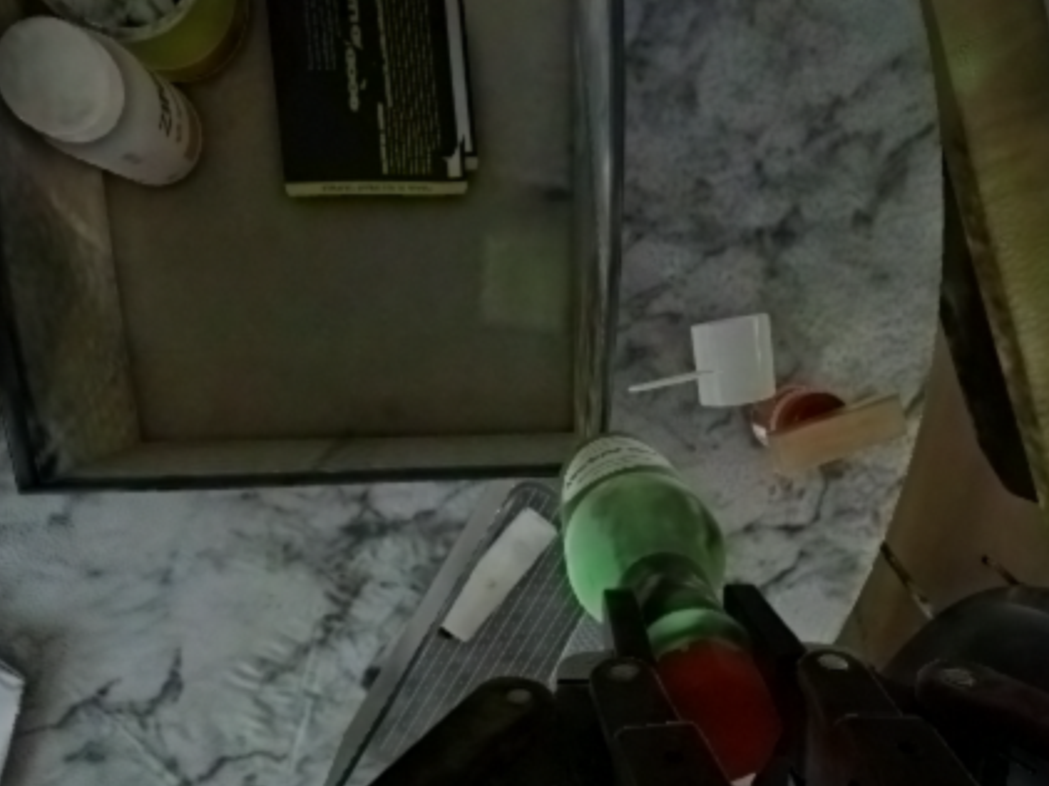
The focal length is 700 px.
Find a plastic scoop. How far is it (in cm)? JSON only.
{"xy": [732, 356], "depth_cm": 40.8}
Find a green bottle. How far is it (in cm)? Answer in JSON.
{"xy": [655, 536], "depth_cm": 19.0}
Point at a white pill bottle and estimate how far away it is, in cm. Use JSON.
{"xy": [172, 150], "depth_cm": 36.3}
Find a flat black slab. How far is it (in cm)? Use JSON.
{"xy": [331, 152], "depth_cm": 39.0}
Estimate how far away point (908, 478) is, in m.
1.291
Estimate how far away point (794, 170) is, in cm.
42.9
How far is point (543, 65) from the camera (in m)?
0.401
